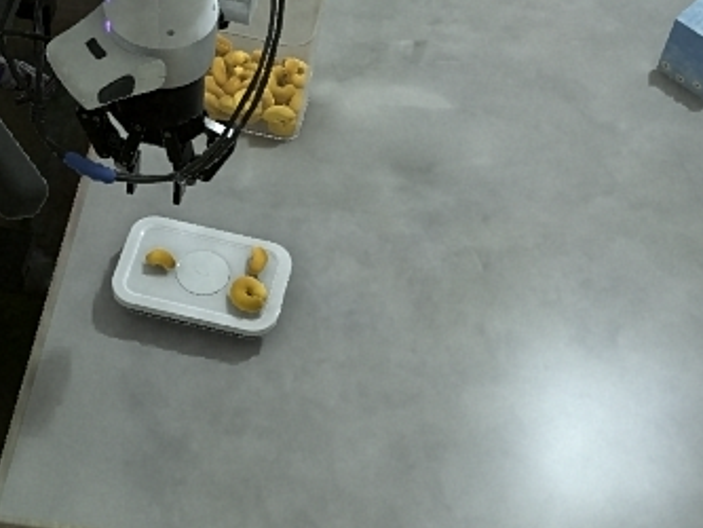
Next, the distance between pixel (98, 309) and the white lid at (176, 300). (Unit: meters) Reply in plain English.
roughly 0.08 m
Next, the distance between pixel (397, 279) and pixel (701, 153). (Unit: meters) Reply in plain English.
roughly 0.39 m
Next, the distance between pixel (110, 455) and pixel (478, 398). (Unit: meters) Reply in plain English.
roughly 0.35 m
Next, the distance between pixel (191, 254) and pixel (530, 457). (Unit: meters) Reply in plain English.
roughly 0.37 m
Say whether pixel (397, 279) is located less than 0.7 m from the camera that shot this.
no
